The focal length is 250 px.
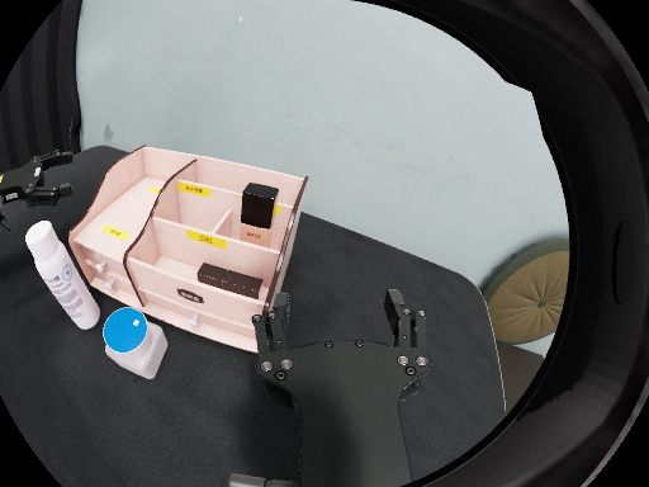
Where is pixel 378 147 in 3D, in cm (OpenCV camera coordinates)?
(9.7, -17.2, 41.4)

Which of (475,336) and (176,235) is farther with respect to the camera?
(475,336)

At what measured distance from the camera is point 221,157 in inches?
20.02

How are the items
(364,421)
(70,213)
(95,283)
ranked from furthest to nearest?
(70,213) → (95,283) → (364,421)

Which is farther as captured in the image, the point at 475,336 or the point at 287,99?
the point at 287,99

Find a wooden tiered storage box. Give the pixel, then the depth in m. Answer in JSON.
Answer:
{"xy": [141, 225], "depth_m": 0.249}

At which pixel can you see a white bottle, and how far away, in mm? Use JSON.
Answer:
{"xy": [61, 264], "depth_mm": 146}

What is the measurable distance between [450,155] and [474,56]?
0.188m

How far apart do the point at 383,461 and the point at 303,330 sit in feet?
0.810

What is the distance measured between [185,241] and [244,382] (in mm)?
172

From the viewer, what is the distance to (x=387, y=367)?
0.110 meters

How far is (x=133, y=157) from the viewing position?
28.1 cm

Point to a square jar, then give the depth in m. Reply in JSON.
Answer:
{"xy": [148, 367], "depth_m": 0.185}

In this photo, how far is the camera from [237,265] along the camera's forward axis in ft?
0.879

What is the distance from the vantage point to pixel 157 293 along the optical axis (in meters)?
0.232

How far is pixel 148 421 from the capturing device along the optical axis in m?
0.160

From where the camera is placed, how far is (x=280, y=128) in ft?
1.439

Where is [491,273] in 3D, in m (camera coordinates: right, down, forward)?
(0.394, 0.070, 0.488)

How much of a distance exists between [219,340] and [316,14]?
1.697 ft

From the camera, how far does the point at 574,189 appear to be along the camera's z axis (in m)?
0.009
